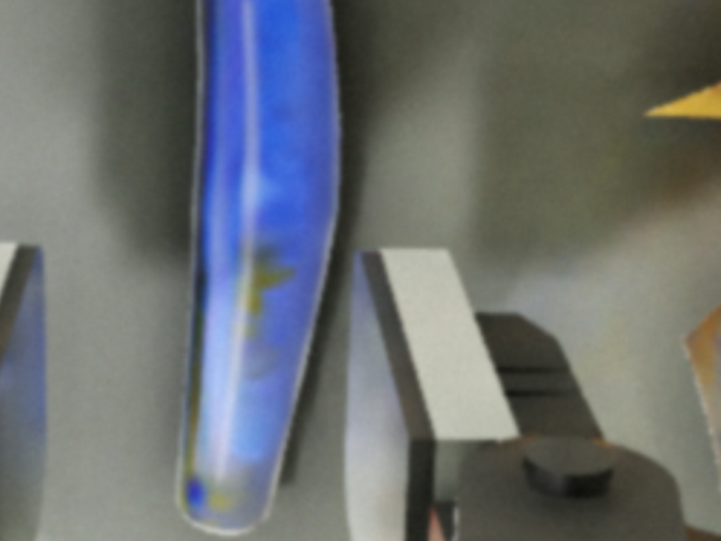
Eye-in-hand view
[INFO] depth to the blue pen cap at (259, 30): 167 millimeters
[INFO] pixel (409, 209) distance to camera: 184 millimeters
[INFO] viewer distance to pixel (154, 507): 193 millimeters
[INFO] pixel (163, 409) depth value: 189 millimeters
[INFO] pixel (386, 371) vs pixel (264, 516) closest: pixel (386, 371)
[INFO] pixel (146, 380) camera distance: 188 millimeters
